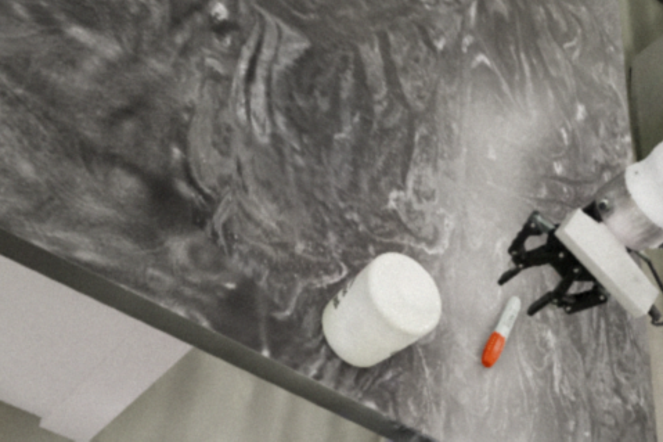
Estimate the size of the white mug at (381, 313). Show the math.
Real size ~ 13.6 cm
Edges: (337, 354), (427, 272)
Apparent size = sqrt((427 - 337)**2 + (354 - 272)**2) = 122 px
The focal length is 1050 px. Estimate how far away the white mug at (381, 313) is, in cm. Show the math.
Distance from the camera = focal length * real size / apparent size = 1050 * 13.6 / 122 = 117.0 cm
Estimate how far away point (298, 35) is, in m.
1.431
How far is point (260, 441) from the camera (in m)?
2.229
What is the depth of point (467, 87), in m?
1.629
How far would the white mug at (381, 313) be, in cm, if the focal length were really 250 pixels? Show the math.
Distance from the camera = focal length * real size / apparent size = 250 * 13.6 / 122 = 27.9 cm
